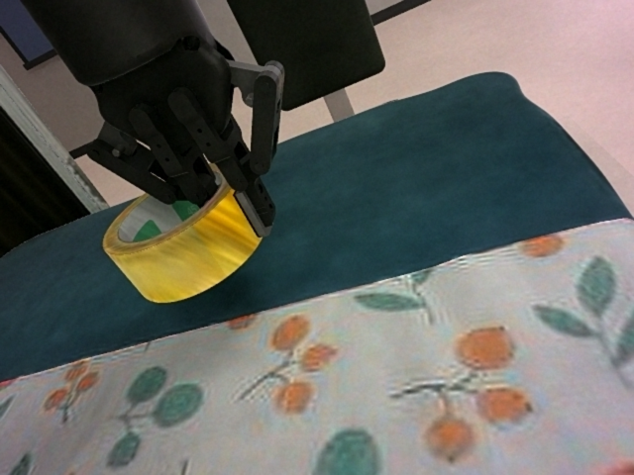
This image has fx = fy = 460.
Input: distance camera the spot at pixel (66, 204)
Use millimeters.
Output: 675 millimeters.
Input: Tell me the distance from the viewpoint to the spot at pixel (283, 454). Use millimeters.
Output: 235 millimeters.
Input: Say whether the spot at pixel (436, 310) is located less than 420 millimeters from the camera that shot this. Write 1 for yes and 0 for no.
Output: 1
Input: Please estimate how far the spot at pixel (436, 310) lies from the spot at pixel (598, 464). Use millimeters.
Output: 107 millimeters.
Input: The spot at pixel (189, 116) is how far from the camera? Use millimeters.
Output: 247 millimeters.
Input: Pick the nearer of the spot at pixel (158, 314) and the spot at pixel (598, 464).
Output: The spot at pixel (598, 464).
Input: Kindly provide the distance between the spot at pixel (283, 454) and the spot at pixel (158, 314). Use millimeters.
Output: 194 millimeters.
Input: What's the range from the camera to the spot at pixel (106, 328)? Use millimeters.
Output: 401 millimeters.
